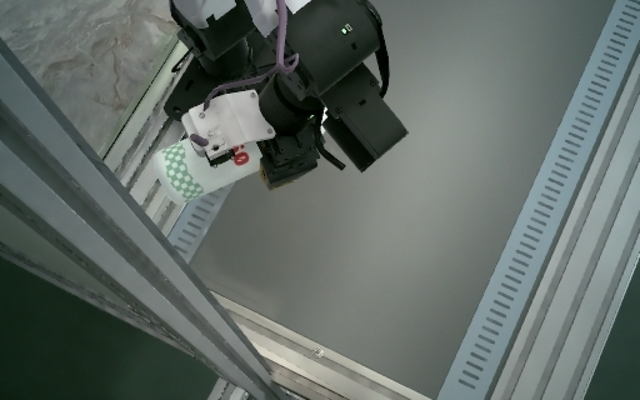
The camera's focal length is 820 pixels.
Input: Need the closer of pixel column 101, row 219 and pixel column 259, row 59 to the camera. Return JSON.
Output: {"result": "pixel column 101, row 219"}
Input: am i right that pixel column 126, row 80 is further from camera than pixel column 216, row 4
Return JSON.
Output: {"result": true}
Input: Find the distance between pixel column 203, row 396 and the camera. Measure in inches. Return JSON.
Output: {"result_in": 66.0}
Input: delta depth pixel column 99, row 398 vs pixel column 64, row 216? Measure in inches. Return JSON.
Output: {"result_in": 53.9}
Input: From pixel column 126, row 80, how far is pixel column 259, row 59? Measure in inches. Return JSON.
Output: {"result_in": 6.9}
